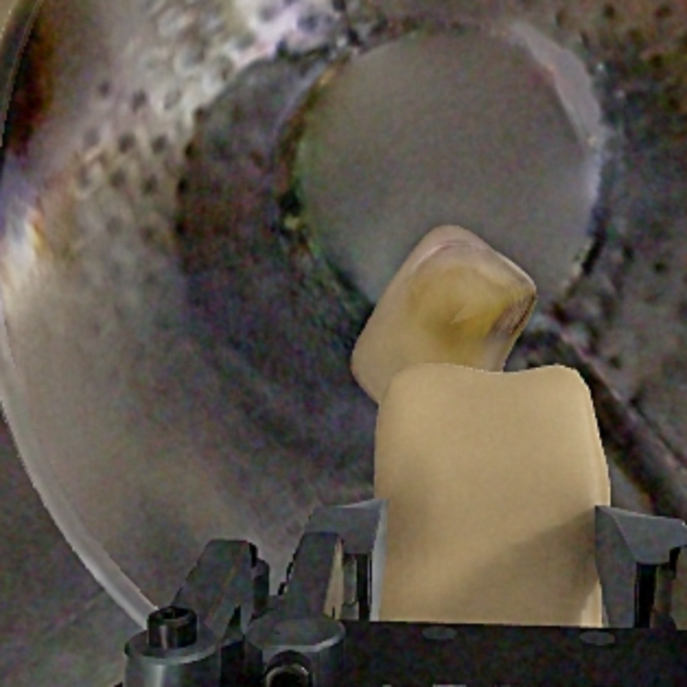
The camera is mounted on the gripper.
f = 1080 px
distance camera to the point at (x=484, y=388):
0.23 m
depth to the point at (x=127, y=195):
0.33 m
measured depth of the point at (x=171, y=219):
0.35 m
